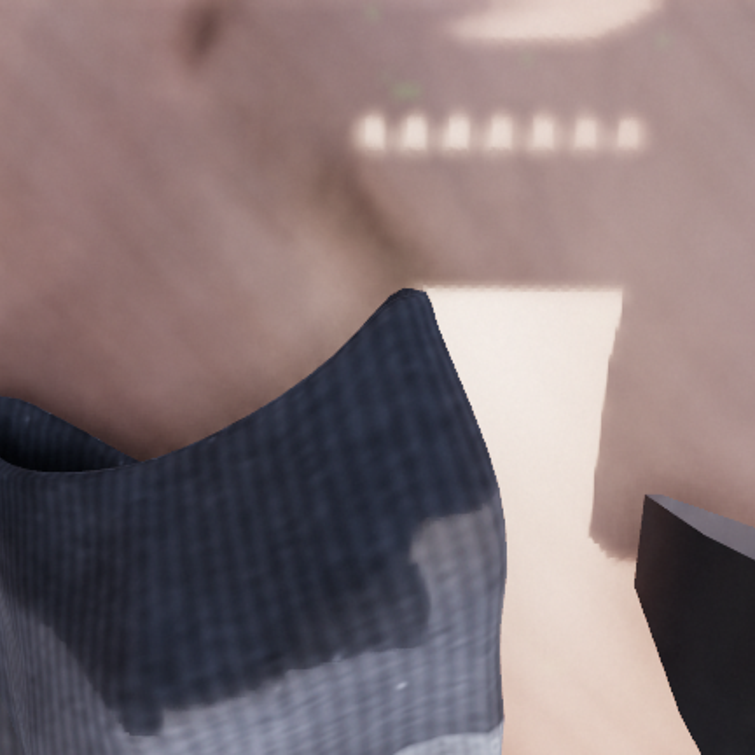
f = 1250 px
Query: Figure out the distance from the fingertips to the point at (263, 381). [centimeters] No need to be exact.
Result: 2 cm
Query: What's the hand-relative offset to the point at (685, 416) (centimeters)? No need to be exact.
Result: right: 5 cm; up: 1 cm; forward: 1 cm
Query: Tell me if the tool tip is pointed at the point at (542, 553) with no more than 5 cm of miss. True or false?
Result: true
